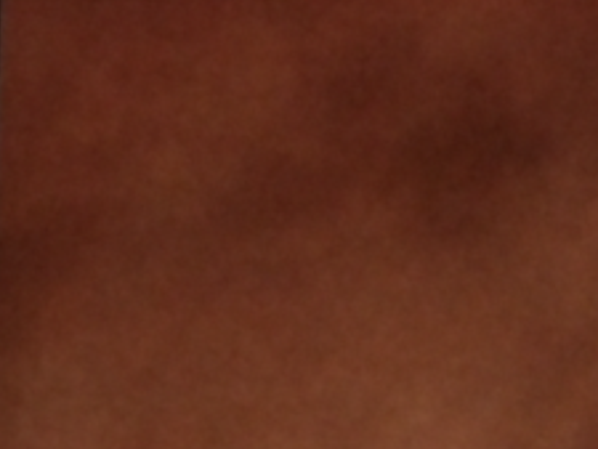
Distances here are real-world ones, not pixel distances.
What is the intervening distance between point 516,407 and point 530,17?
34 mm

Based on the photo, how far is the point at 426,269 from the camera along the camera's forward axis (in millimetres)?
169

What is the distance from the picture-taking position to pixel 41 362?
0.17 m

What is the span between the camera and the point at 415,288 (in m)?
0.17

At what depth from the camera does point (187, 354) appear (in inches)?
6.58

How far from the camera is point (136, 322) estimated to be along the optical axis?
167mm

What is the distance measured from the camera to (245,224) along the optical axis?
6.67 inches

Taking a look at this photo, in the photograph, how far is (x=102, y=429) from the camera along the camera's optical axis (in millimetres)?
166

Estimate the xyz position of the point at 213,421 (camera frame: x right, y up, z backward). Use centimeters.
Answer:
(-0.7, -1.6, -16.6)

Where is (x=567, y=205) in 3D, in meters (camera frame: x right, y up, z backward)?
(0.023, 0.002, -0.171)

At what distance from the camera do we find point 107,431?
6.52 inches

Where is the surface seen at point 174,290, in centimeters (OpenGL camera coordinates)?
(-1.0, -0.5, -16.8)

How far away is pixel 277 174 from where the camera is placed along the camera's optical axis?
17.0 cm
